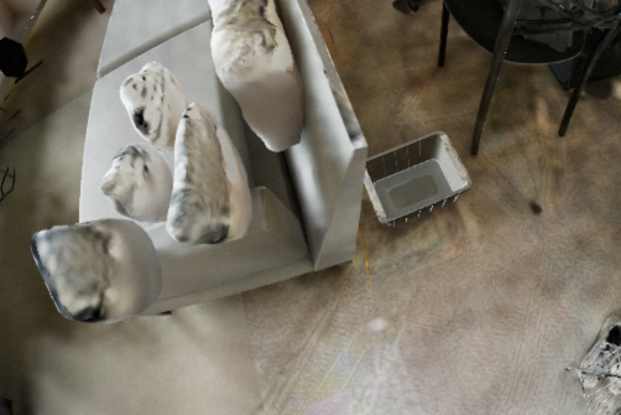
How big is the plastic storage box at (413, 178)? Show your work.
Actual size: about 33.2 cm
Opposite edges: (370, 196), (461, 160)
Size in the image = sqrt((461 - 370)^2 + (196 - 160)^2) = 98 px
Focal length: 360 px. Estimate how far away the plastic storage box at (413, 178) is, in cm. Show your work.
Distance = focal length * actual size / size in the image = 360 * 33.2 / 98 = 122.0 cm
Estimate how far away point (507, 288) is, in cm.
107.2
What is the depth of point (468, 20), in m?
0.986
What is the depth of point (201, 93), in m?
1.122
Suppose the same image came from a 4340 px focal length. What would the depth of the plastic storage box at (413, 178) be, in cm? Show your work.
Distance = focal length * actual size / size in the image = 4340 * 33.2 / 98 = 1470.3 cm
